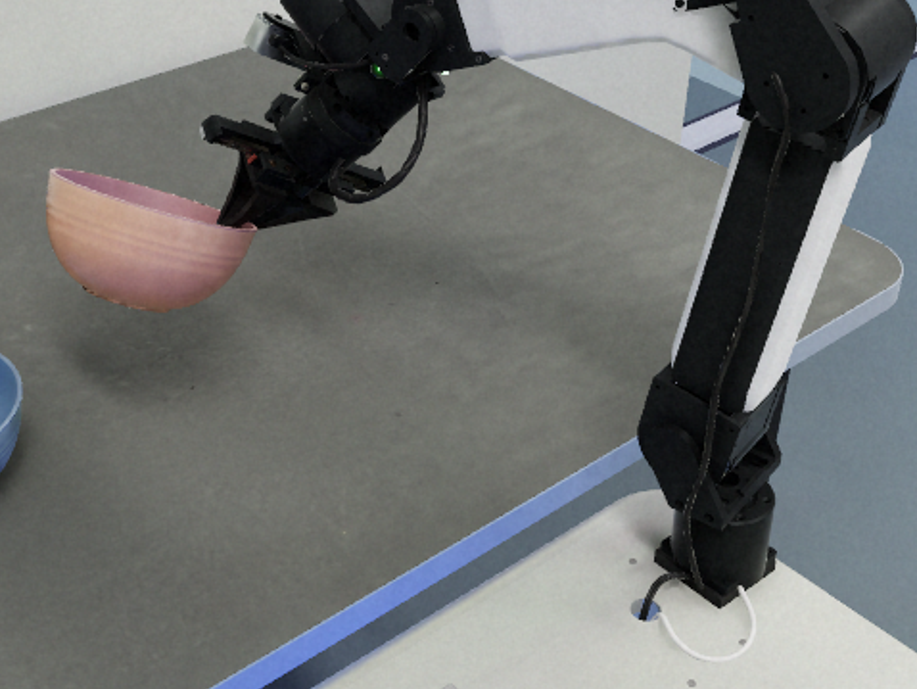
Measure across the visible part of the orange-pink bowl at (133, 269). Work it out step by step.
Physical span ≈ 13.0 cm
Edges: (46, 220), (233, 274)
Span in pixels = √((233 - 46)² + (274 - 220)²) = 195 px
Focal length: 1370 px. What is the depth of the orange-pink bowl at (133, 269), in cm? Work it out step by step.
Depth = focal length · physical span / span in pixels = 1370 · 13.0 / 195 = 91.3 cm
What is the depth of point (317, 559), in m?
0.91
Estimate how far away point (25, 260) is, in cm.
122.6
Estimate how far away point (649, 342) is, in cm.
112.2
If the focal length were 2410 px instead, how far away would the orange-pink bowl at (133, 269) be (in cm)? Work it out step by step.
Depth = focal length · physical span / span in pixels = 2410 · 13.0 / 195 = 160.7 cm
